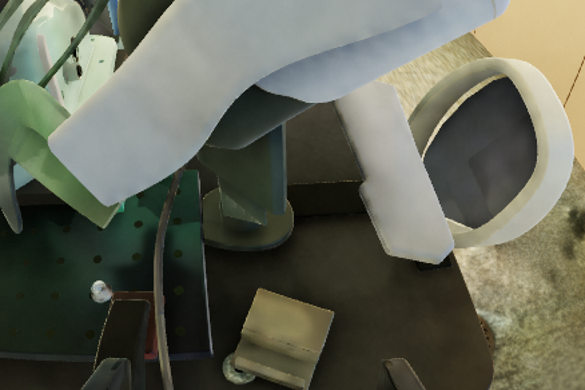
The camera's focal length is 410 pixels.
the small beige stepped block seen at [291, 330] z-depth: 0.199 metres
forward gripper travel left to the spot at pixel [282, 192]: 0.047 metres
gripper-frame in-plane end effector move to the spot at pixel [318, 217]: 0.040 metres right, 0.020 metres up
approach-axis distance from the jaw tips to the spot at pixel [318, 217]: 0.170 metres
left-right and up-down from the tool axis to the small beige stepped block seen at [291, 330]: 0.017 metres right, 0.027 metres down
